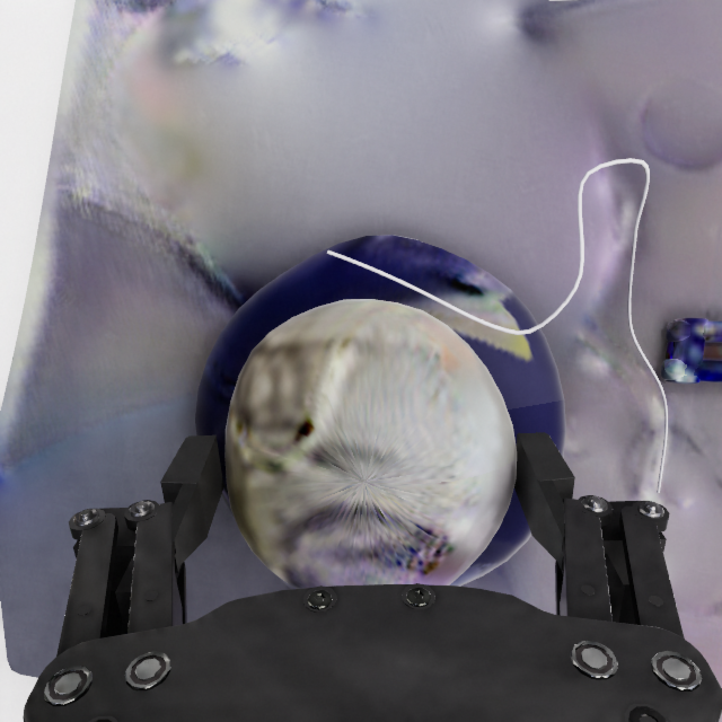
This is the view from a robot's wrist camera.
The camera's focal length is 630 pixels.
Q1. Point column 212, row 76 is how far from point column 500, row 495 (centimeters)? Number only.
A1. 16.0

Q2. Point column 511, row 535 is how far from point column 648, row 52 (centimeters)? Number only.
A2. 16.0

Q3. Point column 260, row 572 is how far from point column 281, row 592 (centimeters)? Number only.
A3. 11.3

